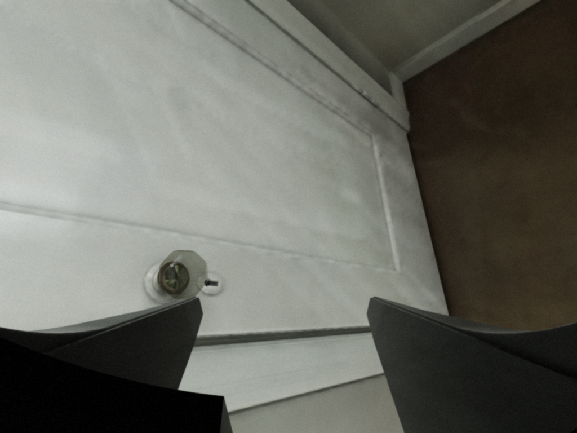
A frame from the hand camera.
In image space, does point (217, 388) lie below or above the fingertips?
below
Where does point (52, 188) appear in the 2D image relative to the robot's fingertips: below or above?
above
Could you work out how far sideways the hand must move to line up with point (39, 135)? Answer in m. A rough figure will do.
left by 0.28
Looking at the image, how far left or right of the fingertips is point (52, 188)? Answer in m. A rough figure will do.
left by 0.26
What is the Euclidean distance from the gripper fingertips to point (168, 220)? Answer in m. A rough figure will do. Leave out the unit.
0.32
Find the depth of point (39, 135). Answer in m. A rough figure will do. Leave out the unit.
0.34
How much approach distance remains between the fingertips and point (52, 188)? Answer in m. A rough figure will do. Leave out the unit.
0.20
